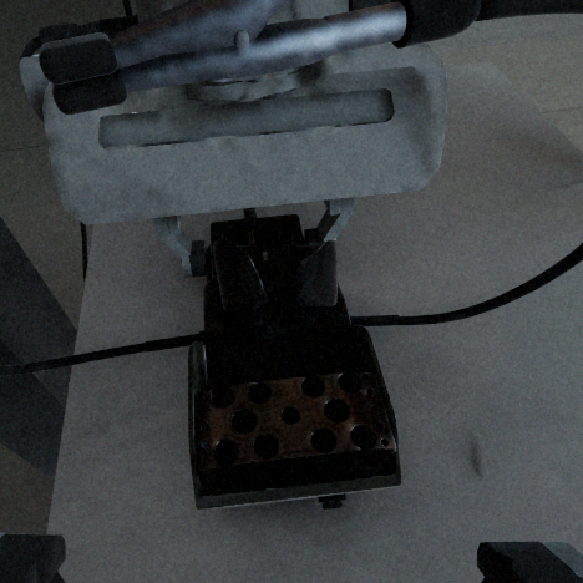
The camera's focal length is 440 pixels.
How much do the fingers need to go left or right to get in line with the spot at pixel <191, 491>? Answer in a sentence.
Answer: Lining my fingers up with the spot at pixel <191, 491> takes a sideways move of 3.5 centimetres left.
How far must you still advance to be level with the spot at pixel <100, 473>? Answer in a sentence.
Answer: Along the tool axis, the spot at pixel <100, 473> sits beyond the tool tip by 13.9 centimetres.
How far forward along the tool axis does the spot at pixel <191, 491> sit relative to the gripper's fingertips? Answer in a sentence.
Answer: The axial distance from the jaws to the spot at pixel <191, 491> is 13.1 centimetres.
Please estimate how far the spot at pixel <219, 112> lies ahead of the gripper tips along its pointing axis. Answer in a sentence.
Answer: In the pointing direction, the distance still to close between the jaws and the spot at pixel <219, 112> is 12.9 centimetres.
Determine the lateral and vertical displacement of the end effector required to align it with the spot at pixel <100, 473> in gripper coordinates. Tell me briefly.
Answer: The gripper should go 8.2 centimetres left and 4.0 centimetres down.
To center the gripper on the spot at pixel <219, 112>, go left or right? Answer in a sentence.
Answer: In this image, the spot at pixel <219, 112> sits on the gripper's left.
